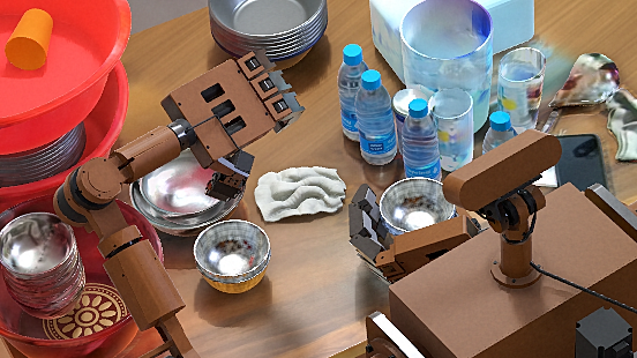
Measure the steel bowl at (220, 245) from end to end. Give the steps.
Real span ~ 11.9 cm
Edge pixels: (193, 250), (269, 250)
Apparent span = 269 - 193 = 76 px
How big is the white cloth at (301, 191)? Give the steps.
Real span ~ 14.7 cm
Edge pixels: (255, 199), (344, 184)
Apparent span = sqrt((344 - 255)**2 + (199 - 184)**2) = 90 px
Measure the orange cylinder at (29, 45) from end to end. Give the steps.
Real span ~ 10.4 cm
Edge pixels: (18, 68), (46, 12)
Apparent span = sqrt((46 - 18)**2 + (68 - 12)**2) = 63 px
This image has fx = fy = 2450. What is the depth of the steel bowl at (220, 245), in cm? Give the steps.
Depth = focal length * real span / apparent span = 2450 * 11.9 / 76 = 383.6 cm
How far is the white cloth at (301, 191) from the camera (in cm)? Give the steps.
Depth = focal length * real span / apparent span = 2450 * 14.7 / 90 = 400.2 cm
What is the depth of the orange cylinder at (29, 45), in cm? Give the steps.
Depth = focal length * real span / apparent span = 2450 * 10.4 / 63 = 404.4 cm
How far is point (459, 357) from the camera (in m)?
3.05
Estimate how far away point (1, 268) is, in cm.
373.5
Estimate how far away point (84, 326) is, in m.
3.80
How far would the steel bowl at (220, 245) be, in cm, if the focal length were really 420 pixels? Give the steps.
Depth = focal length * real span / apparent span = 420 * 11.9 / 76 = 65.8 cm
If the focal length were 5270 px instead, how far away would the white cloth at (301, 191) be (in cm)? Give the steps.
Depth = focal length * real span / apparent span = 5270 * 14.7 / 90 = 860.8 cm
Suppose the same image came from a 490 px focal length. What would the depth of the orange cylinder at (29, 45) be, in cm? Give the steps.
Depth = focal length * real span / apparent span = 490 * 10.4 / 63 = 80.9 cm
